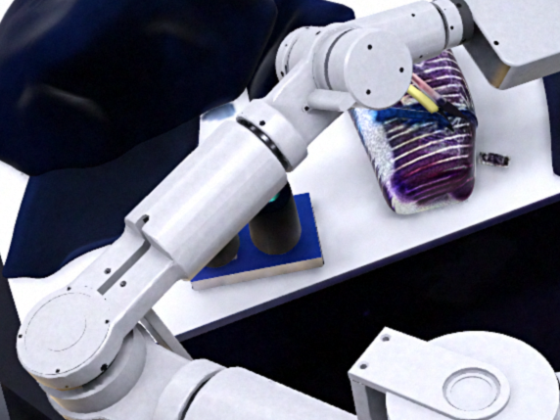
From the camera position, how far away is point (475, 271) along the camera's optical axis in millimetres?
1680

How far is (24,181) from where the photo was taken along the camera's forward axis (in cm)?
141.3

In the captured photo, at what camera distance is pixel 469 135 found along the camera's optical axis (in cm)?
132.7

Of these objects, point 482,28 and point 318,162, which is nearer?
point 482,28

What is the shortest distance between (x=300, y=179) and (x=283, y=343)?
35.1 centimetres

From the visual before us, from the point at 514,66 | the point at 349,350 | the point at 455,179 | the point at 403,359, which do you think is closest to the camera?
the point at 403,359

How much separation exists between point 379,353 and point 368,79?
30.1 cm

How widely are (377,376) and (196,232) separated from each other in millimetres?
270

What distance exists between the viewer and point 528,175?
1370mm

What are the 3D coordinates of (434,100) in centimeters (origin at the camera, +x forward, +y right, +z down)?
(132.7, 17.1, -12.1)

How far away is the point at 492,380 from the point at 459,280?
97.4 centimetres

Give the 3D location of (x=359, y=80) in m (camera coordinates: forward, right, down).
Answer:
(0.964, 0.064, -0.103)

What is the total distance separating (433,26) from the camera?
3.594ft

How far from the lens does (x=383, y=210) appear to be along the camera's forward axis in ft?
4.478

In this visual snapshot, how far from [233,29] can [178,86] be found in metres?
0.099

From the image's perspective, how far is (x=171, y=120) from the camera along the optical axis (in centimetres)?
141.4

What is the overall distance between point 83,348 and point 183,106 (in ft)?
1.761

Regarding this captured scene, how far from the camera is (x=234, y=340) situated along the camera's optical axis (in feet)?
5.488

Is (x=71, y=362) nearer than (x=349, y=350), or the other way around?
(x=71, y=362)

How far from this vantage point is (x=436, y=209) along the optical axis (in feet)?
4.465

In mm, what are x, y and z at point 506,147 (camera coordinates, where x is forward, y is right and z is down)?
(1386, 263, -73)

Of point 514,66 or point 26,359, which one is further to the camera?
point 514,66

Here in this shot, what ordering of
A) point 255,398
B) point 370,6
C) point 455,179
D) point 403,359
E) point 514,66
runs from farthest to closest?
point 370,6
point 455,179
point 514,66
point 255,398
point 403,359
